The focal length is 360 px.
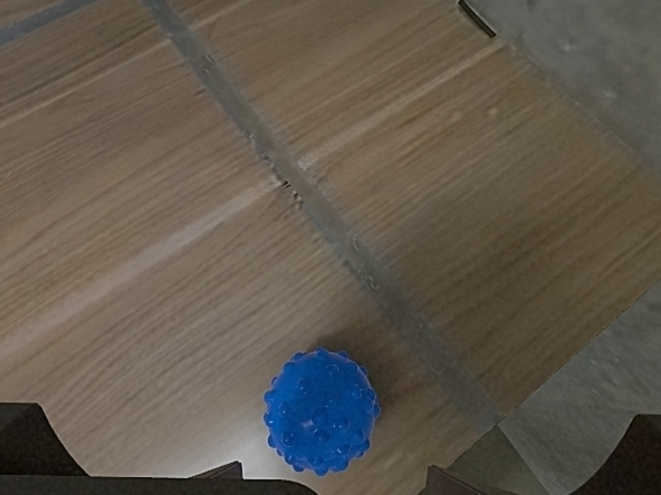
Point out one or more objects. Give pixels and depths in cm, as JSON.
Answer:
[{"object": "blue spiky ball", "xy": [304, 407], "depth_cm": 17.2}]

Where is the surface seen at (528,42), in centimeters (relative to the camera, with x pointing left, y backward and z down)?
(-17.1, -29.7, -17.5)

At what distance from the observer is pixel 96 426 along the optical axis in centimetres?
22.4

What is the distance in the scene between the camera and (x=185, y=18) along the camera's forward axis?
322 millimetres

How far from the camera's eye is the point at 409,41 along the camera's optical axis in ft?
1.01

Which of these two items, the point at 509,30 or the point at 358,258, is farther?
the point at 509,30

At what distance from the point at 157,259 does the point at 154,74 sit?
166mm

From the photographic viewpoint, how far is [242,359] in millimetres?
233

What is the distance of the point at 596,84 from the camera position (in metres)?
0.27

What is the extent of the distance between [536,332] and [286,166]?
210 millimetres

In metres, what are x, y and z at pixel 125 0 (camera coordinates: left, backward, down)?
(0.188, -0.330, -0.230)

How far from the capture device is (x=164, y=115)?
0.29m

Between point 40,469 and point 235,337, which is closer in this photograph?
point 40,469

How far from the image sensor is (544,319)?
0.24 meters

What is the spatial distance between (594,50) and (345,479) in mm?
341

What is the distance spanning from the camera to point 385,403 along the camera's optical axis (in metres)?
0.22

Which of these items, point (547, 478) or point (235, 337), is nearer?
point (235, 337)

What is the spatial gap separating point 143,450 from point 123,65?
0.984ft
